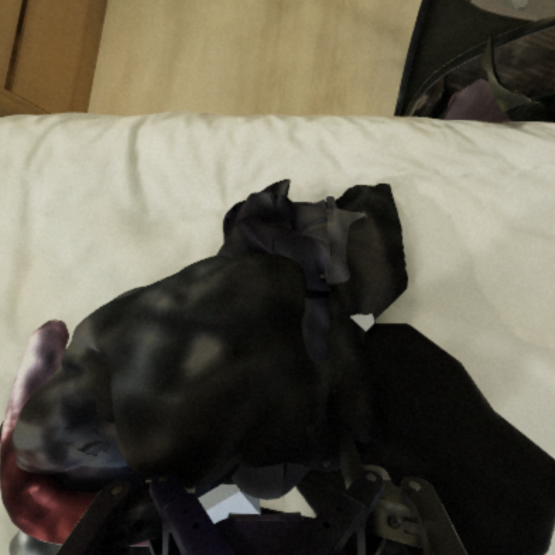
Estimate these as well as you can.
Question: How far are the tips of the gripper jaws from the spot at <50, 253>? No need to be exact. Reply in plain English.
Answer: About 40 cm from the spot at <50, 253>.

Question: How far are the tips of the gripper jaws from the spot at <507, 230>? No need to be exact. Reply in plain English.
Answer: About 27 cm from the spot at <507, 230>.

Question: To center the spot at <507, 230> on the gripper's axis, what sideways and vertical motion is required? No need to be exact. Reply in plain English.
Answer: You'd move 21 cm right and 15 cm up.

